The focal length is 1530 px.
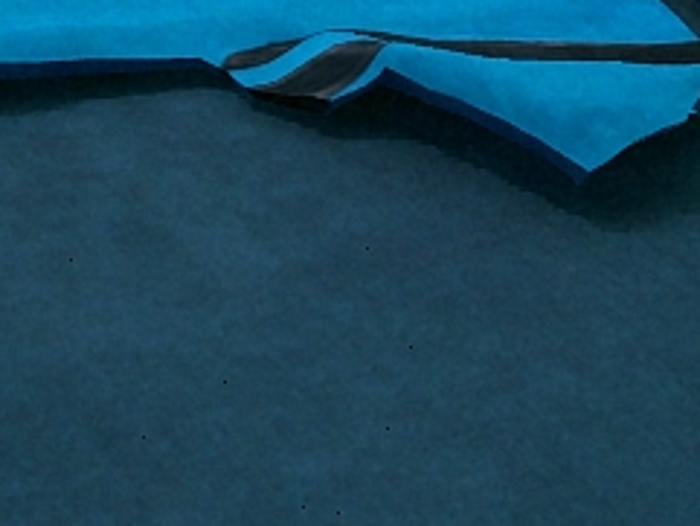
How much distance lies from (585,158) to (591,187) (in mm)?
23

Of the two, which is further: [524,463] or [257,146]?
[257,146]

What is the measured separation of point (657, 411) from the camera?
339 millimetres

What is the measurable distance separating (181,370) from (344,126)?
123mm

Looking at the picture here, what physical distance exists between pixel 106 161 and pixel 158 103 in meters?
0.036

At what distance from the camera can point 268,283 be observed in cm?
35.4

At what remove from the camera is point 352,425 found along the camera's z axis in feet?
1.039

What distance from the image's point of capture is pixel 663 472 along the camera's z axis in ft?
1.055

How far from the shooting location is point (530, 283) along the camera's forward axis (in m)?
0.373

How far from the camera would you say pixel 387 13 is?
0.478 m

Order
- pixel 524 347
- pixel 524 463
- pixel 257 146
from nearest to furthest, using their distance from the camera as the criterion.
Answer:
pixel 524 463 < pixel 524 347 < pixel 257 146

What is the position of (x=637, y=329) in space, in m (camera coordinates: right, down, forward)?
(0.067, 0.016, 0.364)

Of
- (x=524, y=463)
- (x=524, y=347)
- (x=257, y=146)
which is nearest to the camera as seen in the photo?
(x=524, y=463)

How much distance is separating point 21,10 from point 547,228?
15.9 centimetres

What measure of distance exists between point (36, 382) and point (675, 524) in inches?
5.15

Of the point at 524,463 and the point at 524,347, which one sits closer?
the point at 524,463

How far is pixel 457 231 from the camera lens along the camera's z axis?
38.8 centimetres

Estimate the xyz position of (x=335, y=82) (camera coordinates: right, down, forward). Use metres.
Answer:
(-0.004, -0.049, 0.418)

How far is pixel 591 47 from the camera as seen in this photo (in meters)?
0.489

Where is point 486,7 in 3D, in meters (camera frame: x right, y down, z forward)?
(0.043, -0.081, 0.493)

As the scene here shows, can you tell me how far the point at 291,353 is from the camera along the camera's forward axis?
33.4 cm
